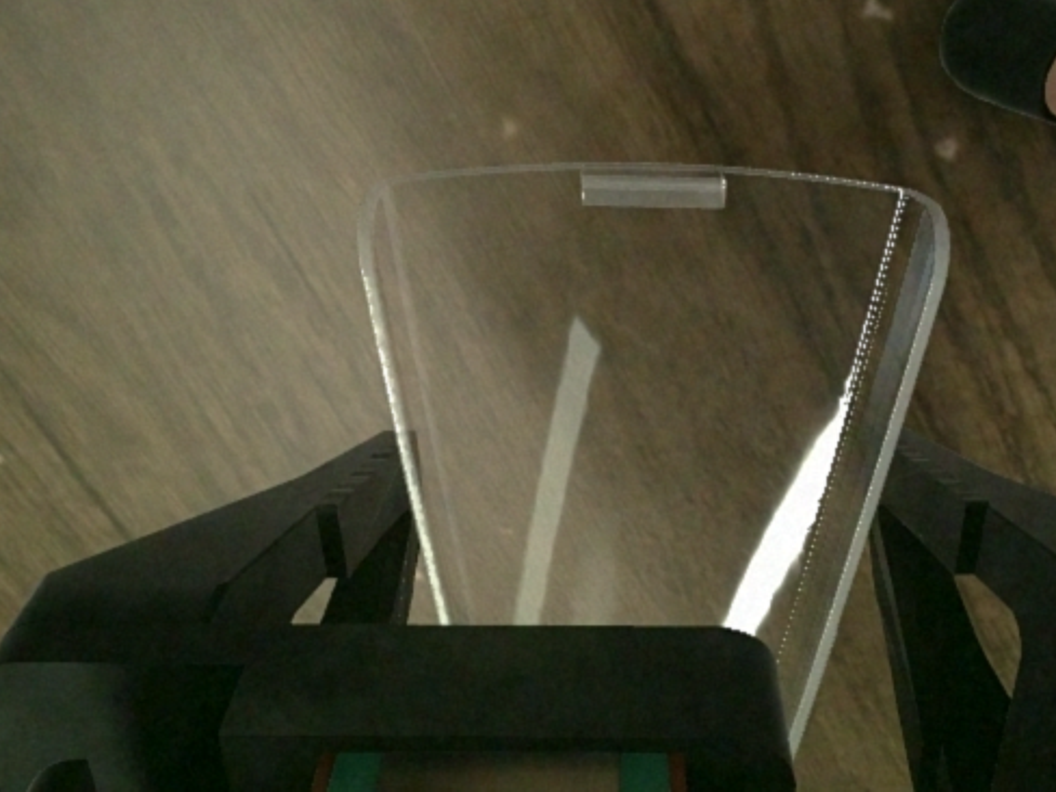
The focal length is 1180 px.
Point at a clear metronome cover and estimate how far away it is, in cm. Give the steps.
Position in the image: (754, 325)
Edges: (372, 327), (882, 484)
Size in pixels = √((882 - 372)² + (484 - 327)²) = 534 px
Real size ≈ 7.5 cm
Depth = focal length × real size / size in pixels = 1180 × 7.5 / 534 = 16.6 cm
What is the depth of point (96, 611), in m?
0.106
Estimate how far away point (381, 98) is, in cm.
19.5
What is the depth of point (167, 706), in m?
0.103
